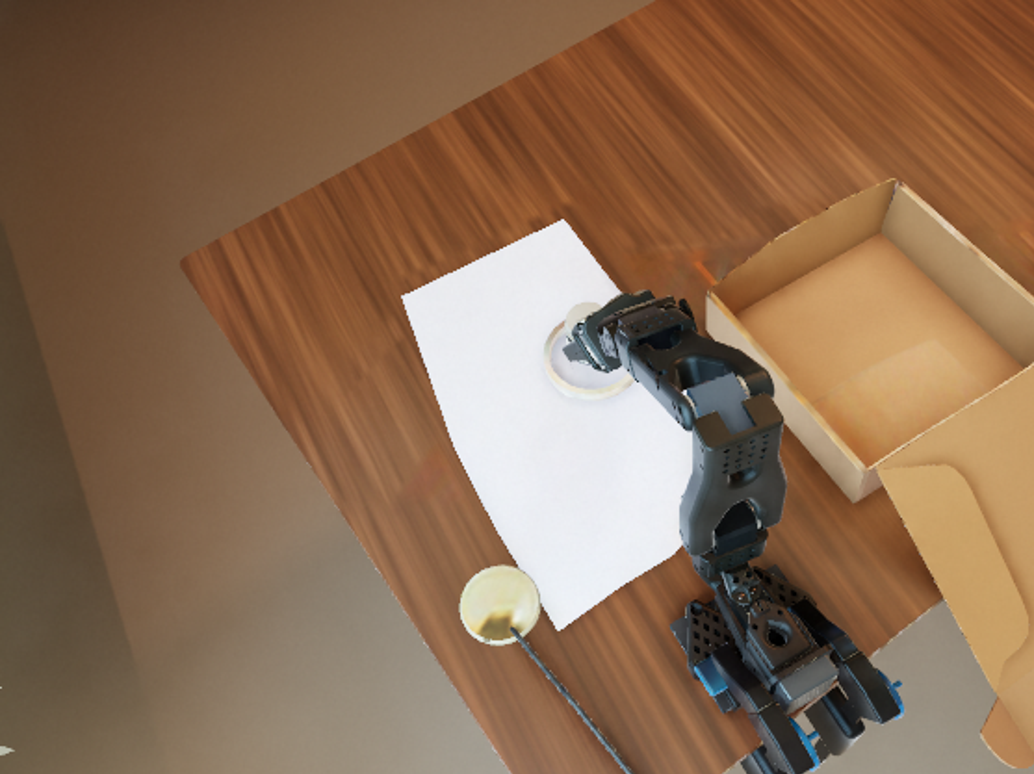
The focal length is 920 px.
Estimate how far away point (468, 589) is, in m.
0.751
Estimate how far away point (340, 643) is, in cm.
152.5
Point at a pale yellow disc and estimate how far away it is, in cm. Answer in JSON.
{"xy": [487, 600], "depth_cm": 74.5}
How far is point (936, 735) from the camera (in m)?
1.388
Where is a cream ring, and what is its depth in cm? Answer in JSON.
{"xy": [555, 333], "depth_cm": 85.5}
